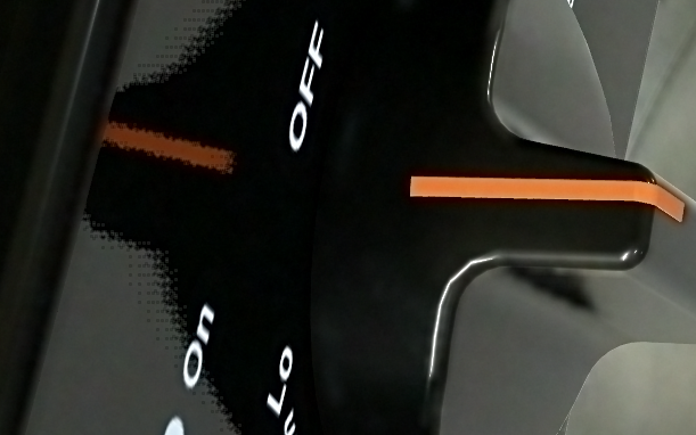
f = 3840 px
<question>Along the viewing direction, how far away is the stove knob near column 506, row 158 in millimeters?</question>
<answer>324</answer>
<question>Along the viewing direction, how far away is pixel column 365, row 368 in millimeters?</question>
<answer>330</answer>
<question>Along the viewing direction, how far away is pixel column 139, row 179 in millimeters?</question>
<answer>293</answer>
